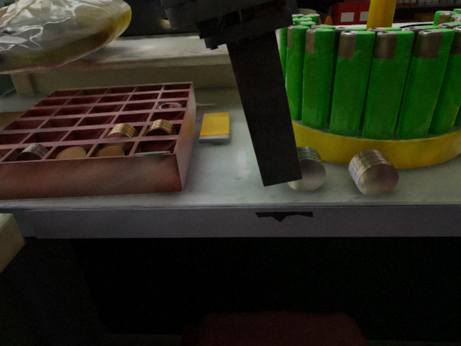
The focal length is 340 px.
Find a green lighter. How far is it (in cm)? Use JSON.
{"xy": [392, 57], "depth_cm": 20.1}
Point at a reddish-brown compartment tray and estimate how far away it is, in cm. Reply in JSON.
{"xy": [100, 109], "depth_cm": 30.0}
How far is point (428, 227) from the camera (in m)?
0.207
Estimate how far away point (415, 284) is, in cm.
83.5
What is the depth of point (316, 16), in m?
0.283
